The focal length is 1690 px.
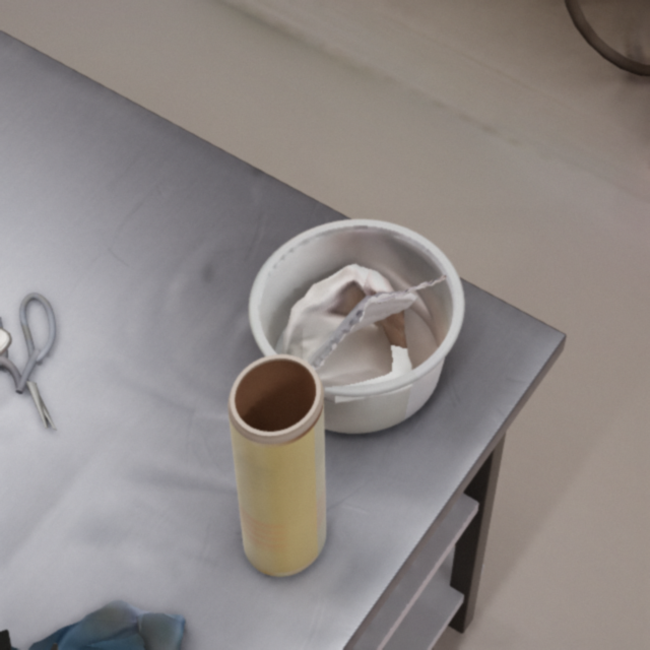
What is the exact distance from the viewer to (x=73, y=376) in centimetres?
196.8

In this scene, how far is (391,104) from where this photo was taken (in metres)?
3.282

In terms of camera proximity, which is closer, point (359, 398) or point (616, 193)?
point (359, 398)

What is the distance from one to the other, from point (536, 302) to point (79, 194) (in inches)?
45.29

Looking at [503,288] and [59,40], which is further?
[59,40]

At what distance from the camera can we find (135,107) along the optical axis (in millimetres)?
2191

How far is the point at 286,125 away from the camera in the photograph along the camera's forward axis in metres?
3.254

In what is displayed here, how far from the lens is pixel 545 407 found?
290.8cm

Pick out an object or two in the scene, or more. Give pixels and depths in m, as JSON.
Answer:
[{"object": "crumpled bag", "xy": [330, 327], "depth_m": 1.875}, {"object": "yellow cylinder", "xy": [289, 404], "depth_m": 1.692}]

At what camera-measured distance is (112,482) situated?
189.1 cm

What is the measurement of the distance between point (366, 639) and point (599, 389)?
896 millimetres

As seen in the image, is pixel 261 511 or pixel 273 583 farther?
pixel 273 583

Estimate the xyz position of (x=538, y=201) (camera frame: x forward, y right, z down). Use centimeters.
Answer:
(315.1, 39.9, -23.0)

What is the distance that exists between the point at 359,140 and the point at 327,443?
1403 mm

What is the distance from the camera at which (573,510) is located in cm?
280.1

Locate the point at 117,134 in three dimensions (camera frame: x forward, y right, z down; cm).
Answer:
(216.6, -26.6, -24.4)

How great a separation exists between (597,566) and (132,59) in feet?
4.507

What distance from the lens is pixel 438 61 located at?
131.58 inches
